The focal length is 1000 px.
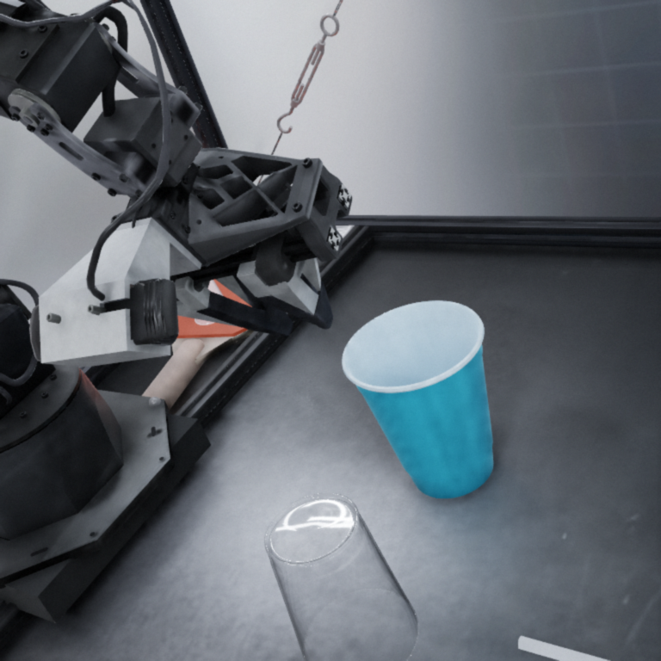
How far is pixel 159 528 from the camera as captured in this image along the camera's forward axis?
755mm

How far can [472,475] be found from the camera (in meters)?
0.671

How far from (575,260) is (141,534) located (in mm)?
438

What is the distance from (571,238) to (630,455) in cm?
28.7

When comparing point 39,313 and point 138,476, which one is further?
point 138,476

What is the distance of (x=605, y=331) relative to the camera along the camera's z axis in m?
0.782

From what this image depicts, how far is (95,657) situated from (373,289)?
1.410 feet

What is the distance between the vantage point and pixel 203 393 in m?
0.860

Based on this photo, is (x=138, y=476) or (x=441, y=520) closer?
(x=441, y=520)

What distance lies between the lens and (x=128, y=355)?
464mm

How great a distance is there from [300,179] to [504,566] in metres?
0.277

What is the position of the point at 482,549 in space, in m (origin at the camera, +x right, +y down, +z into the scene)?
(0.097, 0.140, 0.637)

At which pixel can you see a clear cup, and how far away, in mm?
(344,597), 549 mm

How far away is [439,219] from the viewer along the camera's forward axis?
97.7cm

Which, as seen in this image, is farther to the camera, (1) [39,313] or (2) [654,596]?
(2) [654,596]

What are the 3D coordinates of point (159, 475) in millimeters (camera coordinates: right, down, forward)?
(-126, 107, 735)

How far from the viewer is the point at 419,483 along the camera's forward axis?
68.3cm

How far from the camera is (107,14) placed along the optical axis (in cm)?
48.7
